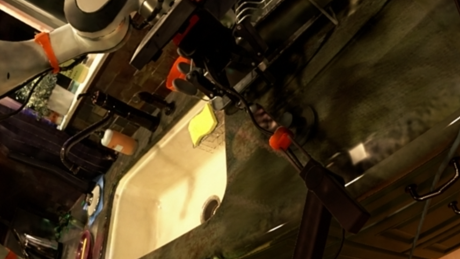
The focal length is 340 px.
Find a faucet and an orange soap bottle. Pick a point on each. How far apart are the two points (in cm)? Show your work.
Faucet: pixel (138, 119), depth ~ 107.3 cm
Orange soap bottle: pixel (118, 141), depth ~ 114.9 cm
Offset across the image ~ 13.0 cm
Depth offset = 114.9 - 107.3 = 7.6 cm
Total distance = sqrt(offset across the image**2 + depth offset**2) = sqrt(13.0**2 + 7.6**2) = 15.1 cm
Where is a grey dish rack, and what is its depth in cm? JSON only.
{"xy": [278, 27], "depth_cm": 58.2}
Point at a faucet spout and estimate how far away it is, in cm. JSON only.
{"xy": [68, 163], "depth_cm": 93.0}
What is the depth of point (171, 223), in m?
1.20
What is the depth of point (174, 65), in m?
1.04
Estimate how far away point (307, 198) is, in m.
0.34
